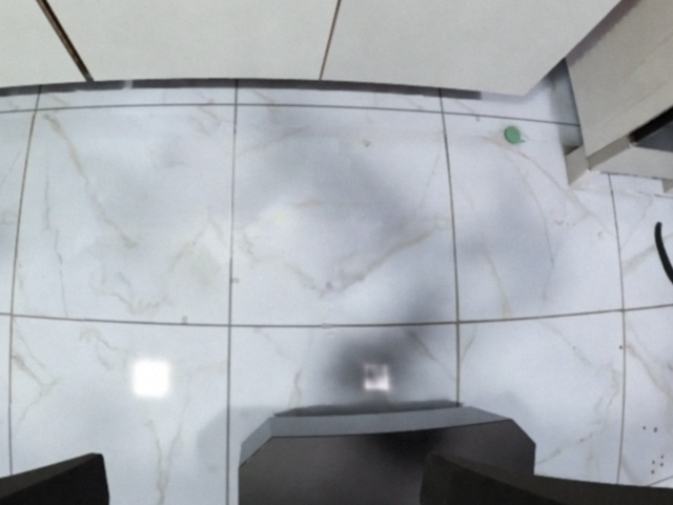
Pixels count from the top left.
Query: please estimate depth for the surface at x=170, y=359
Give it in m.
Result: 1.08 m
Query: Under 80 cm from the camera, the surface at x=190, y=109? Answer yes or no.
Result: no
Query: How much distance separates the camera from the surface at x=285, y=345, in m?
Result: 1.13 m
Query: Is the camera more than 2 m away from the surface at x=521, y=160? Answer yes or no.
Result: no
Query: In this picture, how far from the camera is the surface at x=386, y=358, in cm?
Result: 116 cm
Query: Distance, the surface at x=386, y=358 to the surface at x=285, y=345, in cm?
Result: 24 cm
